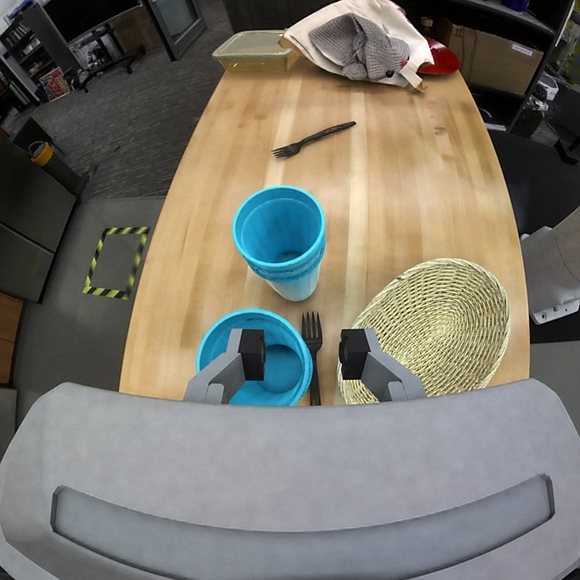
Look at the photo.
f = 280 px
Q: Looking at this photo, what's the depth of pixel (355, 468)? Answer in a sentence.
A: Relative to the camera, pixel (355, 468) sits at a depth of 2.4in.
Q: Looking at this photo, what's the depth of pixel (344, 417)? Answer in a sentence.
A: Relative to the camera, pixel (344, 417) sits at a depth of 2.9in.
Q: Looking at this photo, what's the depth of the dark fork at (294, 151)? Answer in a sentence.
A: Relative to the camera, the dark fork at (294, 151) sits at a depth of 17.0in.
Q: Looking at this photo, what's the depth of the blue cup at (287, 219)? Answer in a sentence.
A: Relative to the camera, the blue cup at (287, 219) sits at a depth of 10.9in.
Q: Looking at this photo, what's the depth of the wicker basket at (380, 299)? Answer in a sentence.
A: Relative to the camera, the wicker basket at (380, 299) sits at a depth of 11.5in.
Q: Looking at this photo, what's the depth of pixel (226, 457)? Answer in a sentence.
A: Relative to the camera, pixel (226, 457) sits at a depth of 2.5in.
